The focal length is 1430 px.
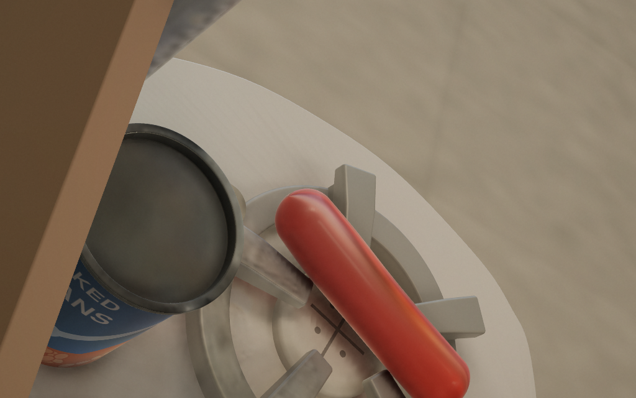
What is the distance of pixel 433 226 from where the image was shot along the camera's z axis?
25.87 inches

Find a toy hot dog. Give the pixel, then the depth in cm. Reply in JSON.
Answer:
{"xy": [361, 285], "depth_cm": 56.3}

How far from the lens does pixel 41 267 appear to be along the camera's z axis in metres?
0.180

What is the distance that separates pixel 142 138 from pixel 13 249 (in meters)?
0.297

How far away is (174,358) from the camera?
55.2cm

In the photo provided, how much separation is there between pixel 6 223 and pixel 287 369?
0.381 metres

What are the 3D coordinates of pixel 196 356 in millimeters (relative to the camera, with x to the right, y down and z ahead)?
(-47, 61, 553)

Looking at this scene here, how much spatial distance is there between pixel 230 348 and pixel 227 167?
8.4 centimetres

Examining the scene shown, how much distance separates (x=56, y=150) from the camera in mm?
199

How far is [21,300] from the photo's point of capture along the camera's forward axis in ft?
0.582

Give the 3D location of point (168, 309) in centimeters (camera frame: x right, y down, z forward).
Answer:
(-4.9, 3.6, 46.3)

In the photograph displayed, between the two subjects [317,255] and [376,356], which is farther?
[376,356]

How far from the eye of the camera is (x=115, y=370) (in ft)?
1.755

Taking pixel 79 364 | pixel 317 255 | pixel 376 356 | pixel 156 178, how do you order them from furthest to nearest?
1. pixel 376 356
2. pixel 317 255
3. pixel 79 364
4. pixel 156 178

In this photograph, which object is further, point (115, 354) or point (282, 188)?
point (282, 188)

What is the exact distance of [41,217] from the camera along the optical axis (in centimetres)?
18.9

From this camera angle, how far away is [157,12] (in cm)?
20.4

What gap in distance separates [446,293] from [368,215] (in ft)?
0.224
